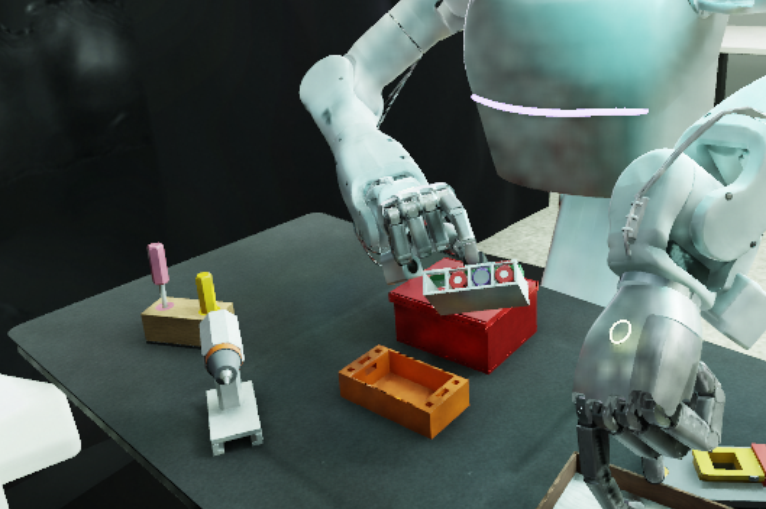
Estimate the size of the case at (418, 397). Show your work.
Real size: about 14.9 cm
Opposite edges: (344, 368), (459, 413)
Size in the image = sqrt((459 - 344)^2 + (413 - 368)^2) = 123 px
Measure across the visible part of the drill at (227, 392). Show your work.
Real size: about 14.1 cm
Opposite edges: (213, 311), (236, 438)
Size in the image = sqrt((236 - 213)^2 + (438 - 311)^2) = 129 px
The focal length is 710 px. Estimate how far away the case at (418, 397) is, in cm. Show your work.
Depth = focal length * real size / size in the image = 710 * 14.9 / 123 = 86.0 cm
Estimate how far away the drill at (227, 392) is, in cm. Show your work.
Depth = focal length * real size / size in the image = 710 * 14.1 / 129 = 77.6 cm
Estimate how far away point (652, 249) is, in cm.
51.6
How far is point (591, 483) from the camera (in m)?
0.521
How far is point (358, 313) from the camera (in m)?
1.061
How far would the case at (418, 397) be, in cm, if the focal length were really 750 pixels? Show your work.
Depth = focal length * real size / size in the image = 750 * 14.9 / 123 = 90.9 cm
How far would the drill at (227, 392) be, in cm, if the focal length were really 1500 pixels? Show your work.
Depth = focal length * real size / size in the image = 1500 * 14.1 / 129 = 164.0 cm
